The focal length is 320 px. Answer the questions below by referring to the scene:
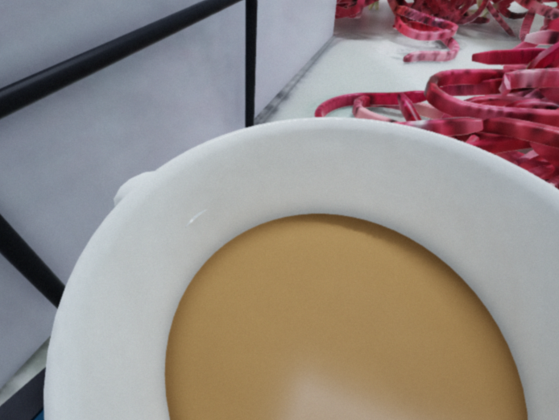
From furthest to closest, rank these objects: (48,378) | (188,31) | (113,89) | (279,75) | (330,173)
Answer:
(279,75), (188,31), (113,89), (330,173), (48,378)

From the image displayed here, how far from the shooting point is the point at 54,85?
88 mm

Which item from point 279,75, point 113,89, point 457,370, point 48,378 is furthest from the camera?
point 279,75

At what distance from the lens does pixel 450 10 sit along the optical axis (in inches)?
15.92

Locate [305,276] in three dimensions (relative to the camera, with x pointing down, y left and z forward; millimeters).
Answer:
(15, -6, 71)

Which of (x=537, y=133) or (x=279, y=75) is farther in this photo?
(x=279, y=75)

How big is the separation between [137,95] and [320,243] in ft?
0.345

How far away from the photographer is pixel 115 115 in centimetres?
12.6

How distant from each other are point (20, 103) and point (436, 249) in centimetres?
10.9

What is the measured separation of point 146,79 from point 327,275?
0.382 feet

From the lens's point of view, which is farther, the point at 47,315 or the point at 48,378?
the point at 47,315

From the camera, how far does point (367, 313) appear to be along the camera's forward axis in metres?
0.063

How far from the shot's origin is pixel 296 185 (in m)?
0.078

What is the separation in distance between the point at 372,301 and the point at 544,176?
16.0 centimetres

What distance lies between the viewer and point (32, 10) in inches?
3.55

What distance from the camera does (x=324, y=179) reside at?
0.077 metres

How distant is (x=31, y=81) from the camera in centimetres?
8.4

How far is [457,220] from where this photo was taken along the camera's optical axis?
0.064m

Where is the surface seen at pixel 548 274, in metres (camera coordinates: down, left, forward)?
(0.010, -0.042, 0.049)

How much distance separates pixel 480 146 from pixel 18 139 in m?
0.205

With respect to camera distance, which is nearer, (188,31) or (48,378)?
(48,378)

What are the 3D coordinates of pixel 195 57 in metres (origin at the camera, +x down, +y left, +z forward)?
(-0.077, 0.043, 0.160)

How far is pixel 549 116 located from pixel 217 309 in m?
0.194
